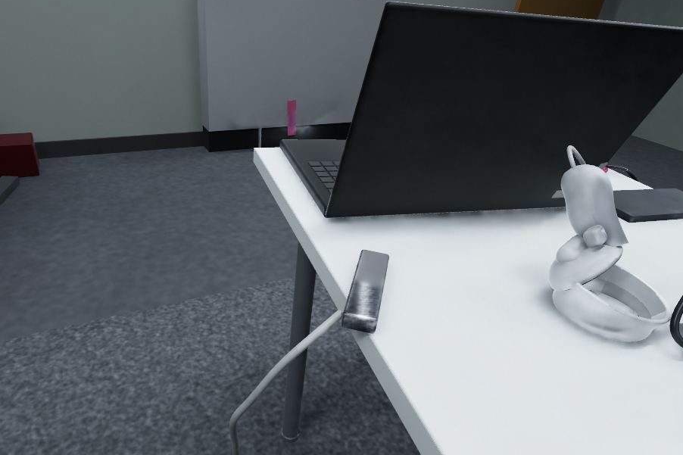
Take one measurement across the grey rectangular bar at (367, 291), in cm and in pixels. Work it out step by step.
Actual span ≈ 2.8 cm
Edge pixels: (350, 288), (382, 294)
Apparent span = sqrt((382 - 350)^2 + (294 - 288)^2) = 33 px
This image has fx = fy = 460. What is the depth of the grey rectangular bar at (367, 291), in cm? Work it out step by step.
Depth = focal length * actual span / apparent span = 460 * 2.8 / 33 = 39.0 cm
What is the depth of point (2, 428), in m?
1.094
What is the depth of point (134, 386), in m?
1.232
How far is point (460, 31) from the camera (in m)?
0.392
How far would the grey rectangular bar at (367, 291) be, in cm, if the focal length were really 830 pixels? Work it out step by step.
Depth = focal length * actual span / apparent span = 830 * 2.8 / 33 = 70.4 cm
